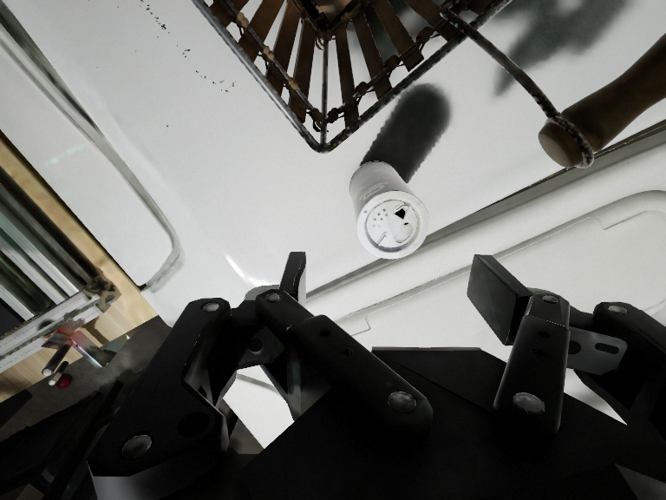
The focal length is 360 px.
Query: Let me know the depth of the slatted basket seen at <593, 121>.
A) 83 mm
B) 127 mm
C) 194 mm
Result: B)
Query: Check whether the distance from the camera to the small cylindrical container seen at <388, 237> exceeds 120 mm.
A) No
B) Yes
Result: B)
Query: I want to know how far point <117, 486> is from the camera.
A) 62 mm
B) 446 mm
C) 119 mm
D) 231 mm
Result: A)
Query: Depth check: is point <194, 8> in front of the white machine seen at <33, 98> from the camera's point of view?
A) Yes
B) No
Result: A)
